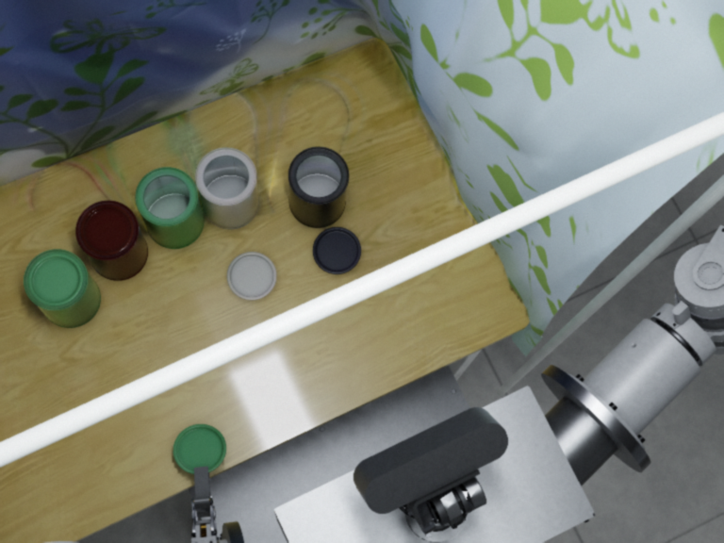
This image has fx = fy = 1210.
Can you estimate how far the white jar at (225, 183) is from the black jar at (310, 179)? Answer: Straight-line distance, the black jar at (310, 179) to the white jar at (225, 183): 0.15 m.
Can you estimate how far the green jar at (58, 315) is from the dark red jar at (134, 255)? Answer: Straight-line distance, the dark red jar at (134, 255) to the green jar at (58, 315): 0.16 m.
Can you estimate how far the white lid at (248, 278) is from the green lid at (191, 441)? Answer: Straight-line distance, the green lid at (191, 441) to the white lid at (248, 278): 0.31 m.
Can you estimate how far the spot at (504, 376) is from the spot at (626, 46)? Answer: Straight-line distance, the spot at (626, 46) to the spot at (504, 376): 1.66 m.
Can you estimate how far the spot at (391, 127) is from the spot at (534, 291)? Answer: Straight-line distance, the spot at (534, 291) to the spot at (391, 127): 0.46 m.
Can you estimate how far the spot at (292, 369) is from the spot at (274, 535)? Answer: Straight-line distance, the spot at (274, 535) to the spot at (292, 369): 0.41 m.
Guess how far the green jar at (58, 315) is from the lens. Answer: In camera coordinates, the green jar at (58, 315) has a depth of 2.00 m.
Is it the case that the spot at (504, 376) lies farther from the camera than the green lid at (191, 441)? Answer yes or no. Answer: yes
